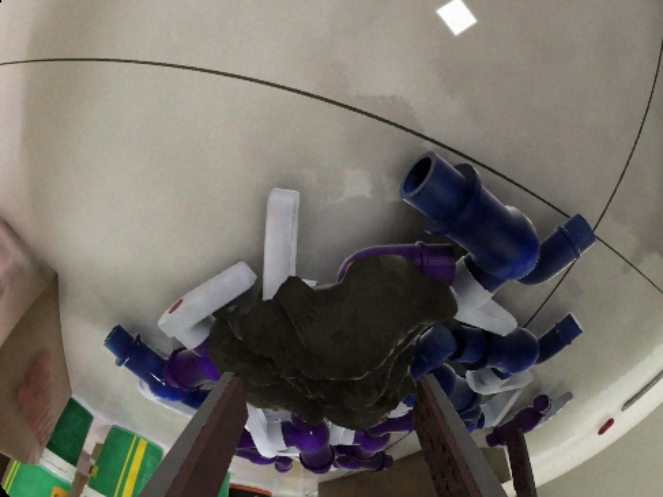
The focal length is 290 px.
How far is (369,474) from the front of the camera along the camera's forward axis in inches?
11.30

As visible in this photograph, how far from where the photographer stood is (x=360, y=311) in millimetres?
84

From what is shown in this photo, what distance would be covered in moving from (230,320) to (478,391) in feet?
0.499

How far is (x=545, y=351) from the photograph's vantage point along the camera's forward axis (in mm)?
133

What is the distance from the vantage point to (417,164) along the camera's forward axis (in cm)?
9.1

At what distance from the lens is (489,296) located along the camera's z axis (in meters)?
0.102

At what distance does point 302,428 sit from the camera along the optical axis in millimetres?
154

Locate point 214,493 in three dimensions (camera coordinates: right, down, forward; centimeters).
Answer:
(-3.2, 6.6, 5.2)

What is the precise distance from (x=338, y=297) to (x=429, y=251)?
3.7 cm

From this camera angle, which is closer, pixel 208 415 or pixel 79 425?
pixel 208 415

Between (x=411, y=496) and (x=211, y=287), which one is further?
(x=411, y=496)

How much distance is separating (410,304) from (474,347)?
0.064 m

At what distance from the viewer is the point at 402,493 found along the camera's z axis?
233 mm

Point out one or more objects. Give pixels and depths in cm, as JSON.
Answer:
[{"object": "dark cloth rag", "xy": [312, 356], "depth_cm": 8.7}, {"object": "blue tap", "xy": [474, 214], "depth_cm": 8.1}]

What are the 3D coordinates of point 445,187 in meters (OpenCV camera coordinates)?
(0.034, -0.018, 0.079)

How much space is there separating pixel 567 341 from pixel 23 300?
33.3 cm

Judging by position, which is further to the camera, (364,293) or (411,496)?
(411,496)

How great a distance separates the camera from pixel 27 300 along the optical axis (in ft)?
0.336
